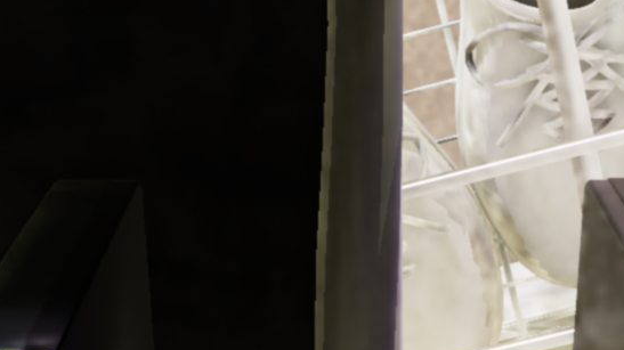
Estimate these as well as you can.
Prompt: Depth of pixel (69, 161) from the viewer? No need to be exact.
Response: ~5 in

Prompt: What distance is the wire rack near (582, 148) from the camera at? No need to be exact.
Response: ~7 in

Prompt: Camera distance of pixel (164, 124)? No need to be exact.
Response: ~5 in

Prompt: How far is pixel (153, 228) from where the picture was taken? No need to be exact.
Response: ~6 in

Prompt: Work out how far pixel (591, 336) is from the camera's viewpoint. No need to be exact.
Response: ~4 in

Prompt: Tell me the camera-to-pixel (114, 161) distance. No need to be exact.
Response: ~5 in

